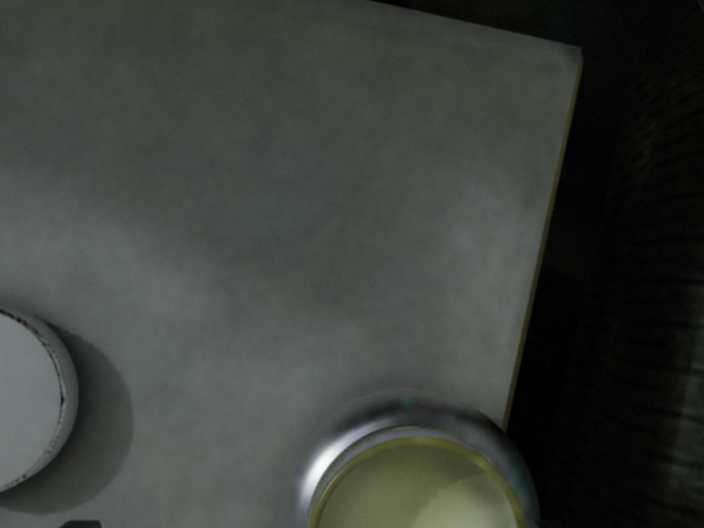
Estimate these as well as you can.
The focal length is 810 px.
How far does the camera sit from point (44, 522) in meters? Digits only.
0.279
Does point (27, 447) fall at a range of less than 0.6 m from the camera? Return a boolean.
true
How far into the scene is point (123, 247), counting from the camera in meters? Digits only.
0.283
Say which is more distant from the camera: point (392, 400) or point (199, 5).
point (199, 5)
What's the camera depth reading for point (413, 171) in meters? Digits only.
0.286
